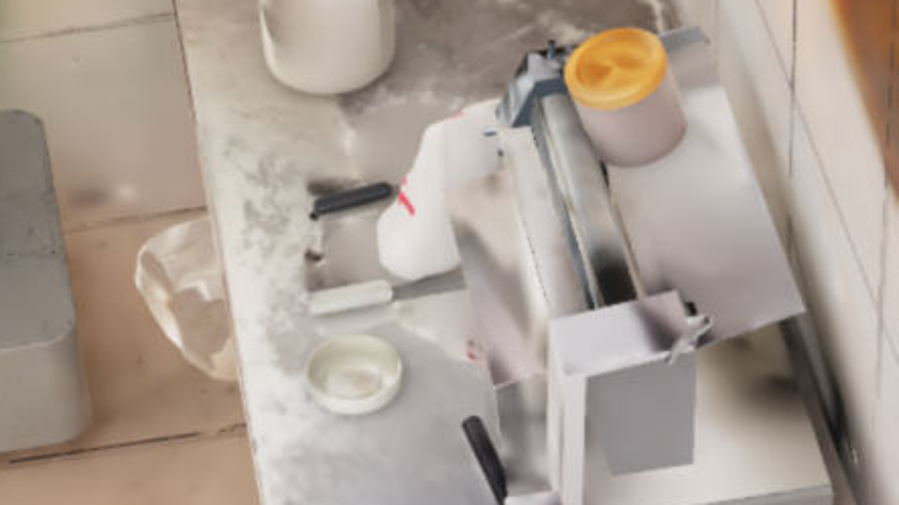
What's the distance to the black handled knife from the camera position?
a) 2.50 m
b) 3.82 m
b
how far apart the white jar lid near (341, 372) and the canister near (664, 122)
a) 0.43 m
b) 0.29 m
a
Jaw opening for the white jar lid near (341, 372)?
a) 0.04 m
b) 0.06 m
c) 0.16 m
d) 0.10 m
d
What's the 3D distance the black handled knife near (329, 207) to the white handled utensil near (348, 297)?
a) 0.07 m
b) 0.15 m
b
